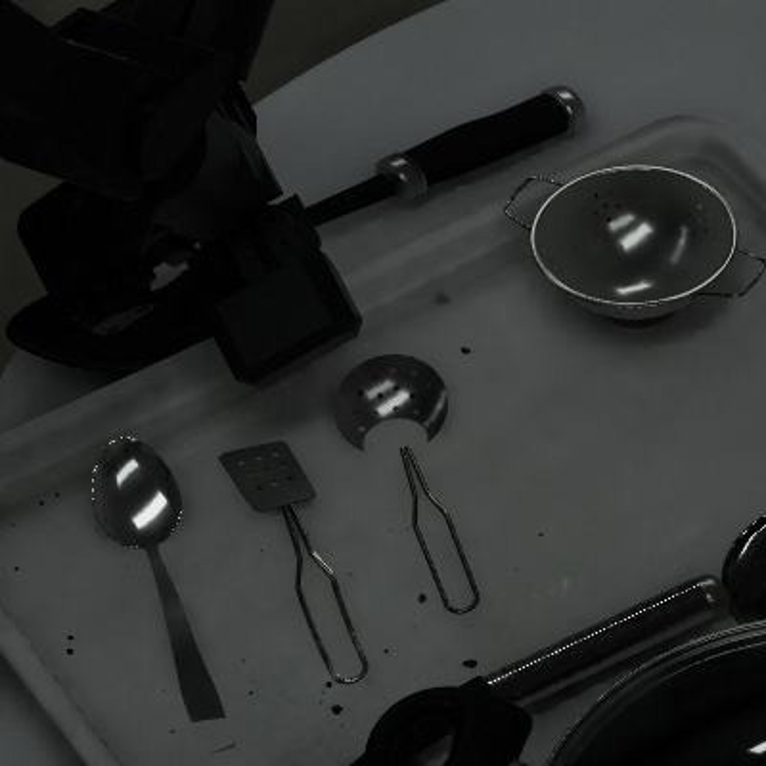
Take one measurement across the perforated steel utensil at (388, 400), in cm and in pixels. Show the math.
Actual span ~ 5.3 cm
Endpoints: (333, 409), (446, 392)
Span in the image = sqrt((446 - 333)**2 + (409 - 392)**2) = 114 px
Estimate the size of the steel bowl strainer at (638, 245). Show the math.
Actual span ~ 9.6 cm
Endpoints: (534, 259), (738, 233)
Span in the image = sqrt((738 - 534)**2 + (259 - 233)**2) = 206 px
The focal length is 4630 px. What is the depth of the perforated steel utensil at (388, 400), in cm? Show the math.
Depth = focal length * actual span / span in the image = 4630 * 5.3 / 114 = 215.3 cm
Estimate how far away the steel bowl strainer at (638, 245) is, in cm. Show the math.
Depth = focal length * actual span / span in the image = 4630 * 9.6 / 206 = 215.8 cm
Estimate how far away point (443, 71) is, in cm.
231.9
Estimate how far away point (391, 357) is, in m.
2.15
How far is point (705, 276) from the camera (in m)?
2.18
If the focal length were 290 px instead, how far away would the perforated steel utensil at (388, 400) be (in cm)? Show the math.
Depth = focal length * actual span / span in the image = 290 * 5.3 / 114 = 13.5 cm
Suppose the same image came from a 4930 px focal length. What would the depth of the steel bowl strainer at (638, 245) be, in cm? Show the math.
Depth = focal length * actual span / span in the image = 4930 * 9.6 / 206 = 229.7 cm
